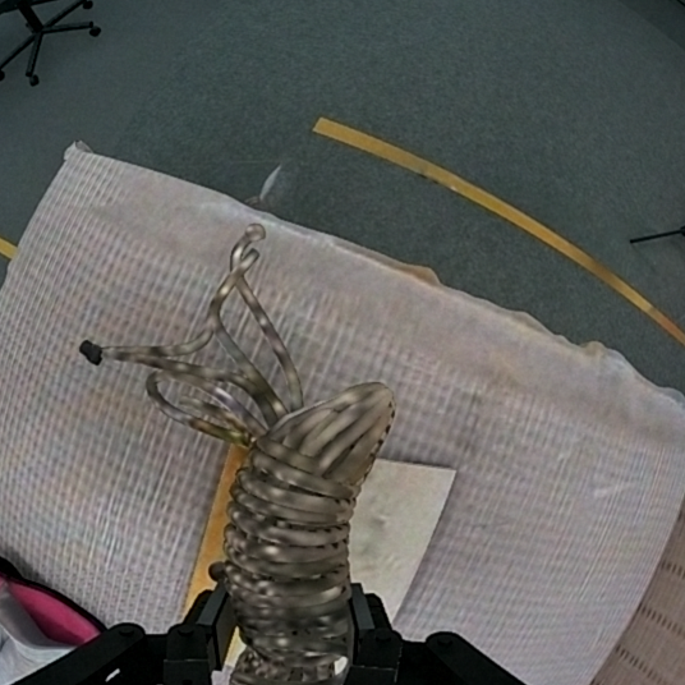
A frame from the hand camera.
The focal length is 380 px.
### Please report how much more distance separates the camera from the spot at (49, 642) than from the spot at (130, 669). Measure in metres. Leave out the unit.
0.110

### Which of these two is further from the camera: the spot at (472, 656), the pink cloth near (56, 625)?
pink cloth near (56, 625)

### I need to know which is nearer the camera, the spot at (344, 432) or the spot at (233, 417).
spot at (344, 432)

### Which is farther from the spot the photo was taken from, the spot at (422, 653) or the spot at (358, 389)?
spot at (358, 389)

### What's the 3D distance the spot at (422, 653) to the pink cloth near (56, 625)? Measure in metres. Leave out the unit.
0.325

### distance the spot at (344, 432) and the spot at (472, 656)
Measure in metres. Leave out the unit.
0.084

